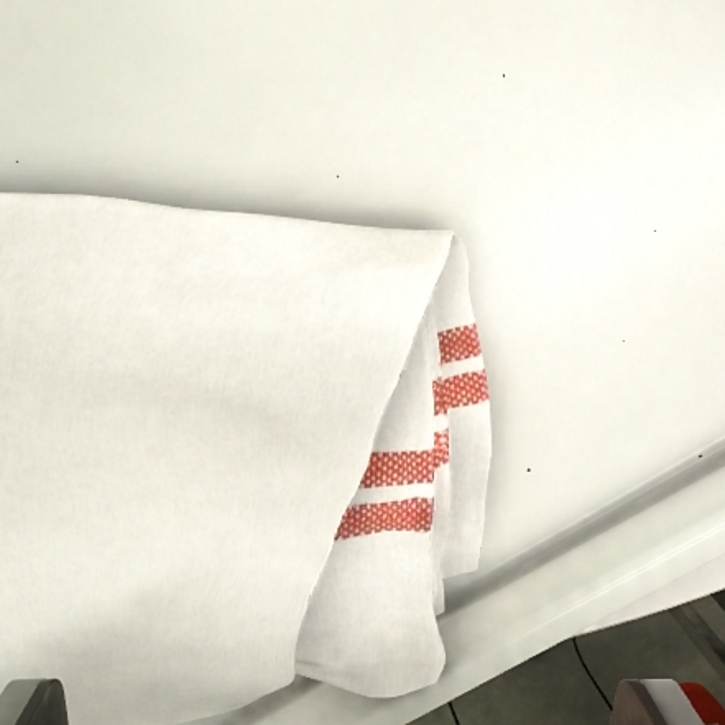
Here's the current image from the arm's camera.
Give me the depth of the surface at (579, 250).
about 0.216m
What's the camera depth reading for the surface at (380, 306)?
about 0.174m
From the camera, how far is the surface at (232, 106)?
about 0.199m
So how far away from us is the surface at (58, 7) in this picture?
about 0.190m
